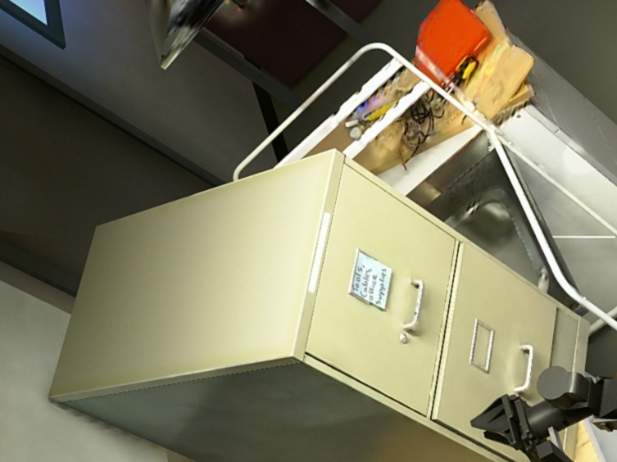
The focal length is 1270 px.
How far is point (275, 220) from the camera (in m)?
2.182
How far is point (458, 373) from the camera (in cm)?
227.8
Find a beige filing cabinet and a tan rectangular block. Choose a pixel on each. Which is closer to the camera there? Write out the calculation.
Beige filing cabinet: at (198, 349), depth ≈ 219.0 cm
Tan rectangular block: at (510, 81), depth ≈ 307.0 cm
Comparison: 219.0 < 307.0
Answer: beige filing cabinet
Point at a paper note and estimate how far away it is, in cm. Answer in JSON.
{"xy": [371, 289], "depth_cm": 215.2}
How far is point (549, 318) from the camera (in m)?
2.505
